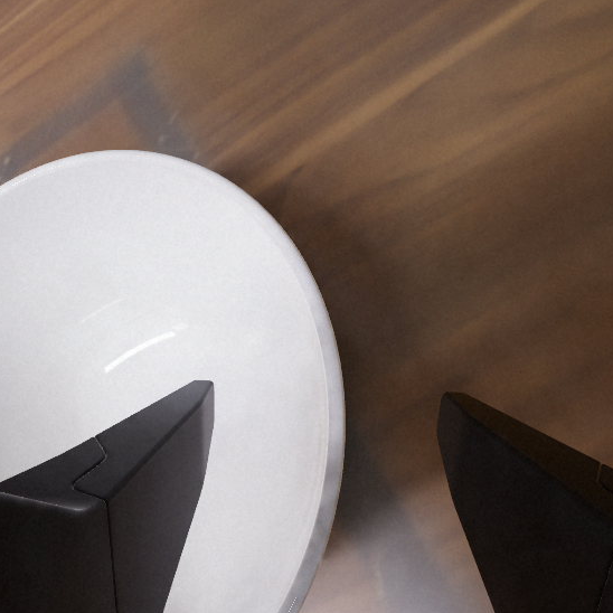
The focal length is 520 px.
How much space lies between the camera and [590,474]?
73mm

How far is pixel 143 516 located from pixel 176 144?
0.574 feet

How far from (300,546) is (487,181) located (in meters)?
0.125

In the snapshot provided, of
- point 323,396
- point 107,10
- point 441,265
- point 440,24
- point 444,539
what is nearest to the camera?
point 323,396

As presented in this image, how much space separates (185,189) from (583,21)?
14.5 cm

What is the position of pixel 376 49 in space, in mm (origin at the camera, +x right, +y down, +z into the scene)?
(26, -96, 200)

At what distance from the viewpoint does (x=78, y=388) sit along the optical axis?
0.578 feet

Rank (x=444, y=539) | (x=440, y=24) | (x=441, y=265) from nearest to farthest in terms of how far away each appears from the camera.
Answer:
(x=444, y=539), (x=441, y=265), (x=440, y=24)

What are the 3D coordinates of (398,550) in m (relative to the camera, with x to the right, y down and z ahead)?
(0.026, 0.069, 0.150)

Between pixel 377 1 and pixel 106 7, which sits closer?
pixel 377 1

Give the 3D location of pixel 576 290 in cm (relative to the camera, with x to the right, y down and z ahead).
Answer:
(7.7, -0.5, 15.8)

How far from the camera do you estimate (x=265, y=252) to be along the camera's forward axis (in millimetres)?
129

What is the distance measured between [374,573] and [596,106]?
6.15 inches

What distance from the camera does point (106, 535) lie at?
0.058 metres

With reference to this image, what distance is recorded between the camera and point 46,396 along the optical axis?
0.567 feet

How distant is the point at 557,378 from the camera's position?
0.153 meters

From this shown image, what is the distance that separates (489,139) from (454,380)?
0.264 feet

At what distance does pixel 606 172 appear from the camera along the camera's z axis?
0.166m

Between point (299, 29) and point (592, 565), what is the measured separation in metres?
0.208

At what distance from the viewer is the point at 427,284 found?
0.170 metres

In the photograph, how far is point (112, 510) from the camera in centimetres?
5.9

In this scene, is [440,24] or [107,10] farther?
[107,10]

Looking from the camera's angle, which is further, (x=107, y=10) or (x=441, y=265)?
(x=107, y=10)
